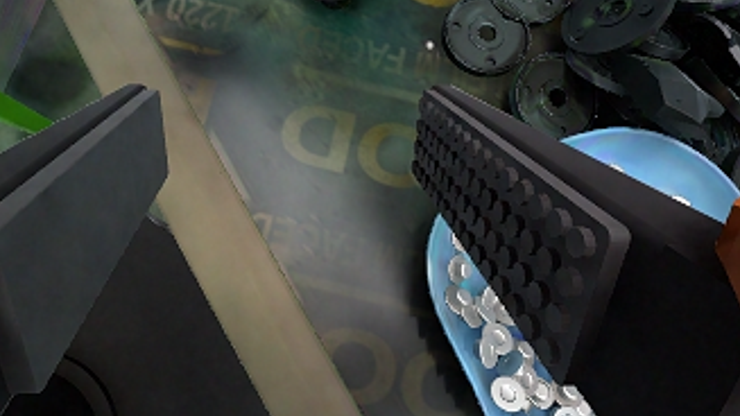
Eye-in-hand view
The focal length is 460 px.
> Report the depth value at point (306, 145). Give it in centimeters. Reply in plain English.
In this image, the depth of point (306, 145) is roughly 21.5 cm.
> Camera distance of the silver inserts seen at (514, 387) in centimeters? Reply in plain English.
The picture puts the silver inserts seen at (514, 387) at a depth of 19.5 cm.
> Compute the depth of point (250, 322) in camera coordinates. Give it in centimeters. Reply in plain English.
Point (250, 322) has a depth from the camera of 19.4 cm.
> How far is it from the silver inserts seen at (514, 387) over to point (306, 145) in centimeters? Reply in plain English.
A string stretched from the silver inserts seen at (514, 387) to point (306, 145) would measure 13.3 cm.
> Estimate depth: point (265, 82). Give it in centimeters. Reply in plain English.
The distance between the lens and point (265, 82) is 21.6 cm.
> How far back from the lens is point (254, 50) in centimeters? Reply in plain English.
Point (254, 50) lies at roughly 21.7 cm from the camera.
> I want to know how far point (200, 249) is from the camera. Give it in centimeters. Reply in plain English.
Measured from the camera, point (200, 249) is 19.4 cm away.
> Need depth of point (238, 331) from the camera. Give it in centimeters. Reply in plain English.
Seen from the camera, point (238, 331) lies at a depth of 19.2 cm.
